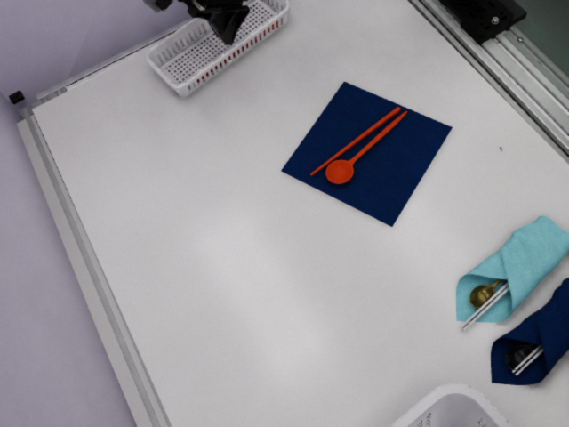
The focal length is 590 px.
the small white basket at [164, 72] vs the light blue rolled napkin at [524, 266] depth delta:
258 mm
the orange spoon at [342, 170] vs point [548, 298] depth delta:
121 mm
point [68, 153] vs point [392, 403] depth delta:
243 mm
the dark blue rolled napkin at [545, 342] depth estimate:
751 mm
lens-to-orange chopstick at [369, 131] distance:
944 mm
